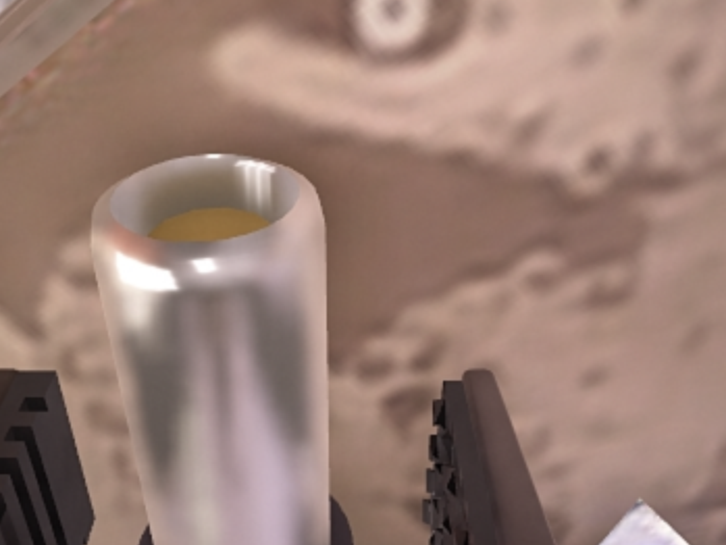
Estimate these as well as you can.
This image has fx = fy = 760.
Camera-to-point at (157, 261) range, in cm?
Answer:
Somewhere near 6.3cm.
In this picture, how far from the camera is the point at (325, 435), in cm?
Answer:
8.6cm or so.
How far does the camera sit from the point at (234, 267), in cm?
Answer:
It's 6.4cm away.
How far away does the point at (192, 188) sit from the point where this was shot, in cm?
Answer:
8.0cm.
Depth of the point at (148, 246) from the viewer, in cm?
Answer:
It's about 6.4cm away.
